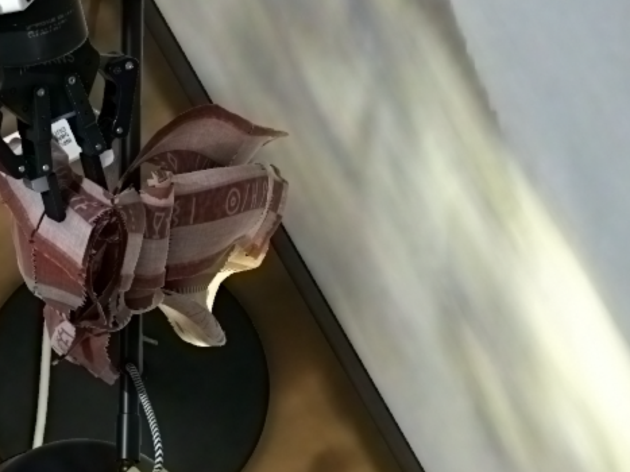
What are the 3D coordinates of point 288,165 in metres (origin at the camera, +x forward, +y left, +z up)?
(5.677, 0.025, 0.064)

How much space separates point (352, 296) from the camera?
5.683m

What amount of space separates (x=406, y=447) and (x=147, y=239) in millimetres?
1294

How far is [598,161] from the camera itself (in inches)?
182.52

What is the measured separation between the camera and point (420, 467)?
226.52 inches

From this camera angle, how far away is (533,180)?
4.848m

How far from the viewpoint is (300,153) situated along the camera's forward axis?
560.3 cm

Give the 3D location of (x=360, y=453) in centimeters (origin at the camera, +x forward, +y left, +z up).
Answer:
(584.2, -4.3, -20.4)

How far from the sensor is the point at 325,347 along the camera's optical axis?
5.873 meters

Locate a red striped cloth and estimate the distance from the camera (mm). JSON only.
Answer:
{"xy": [131, 229], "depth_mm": 4463}

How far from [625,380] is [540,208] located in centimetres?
15.1

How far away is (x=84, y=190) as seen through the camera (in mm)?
4491

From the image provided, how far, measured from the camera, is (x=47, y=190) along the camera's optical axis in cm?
447.5
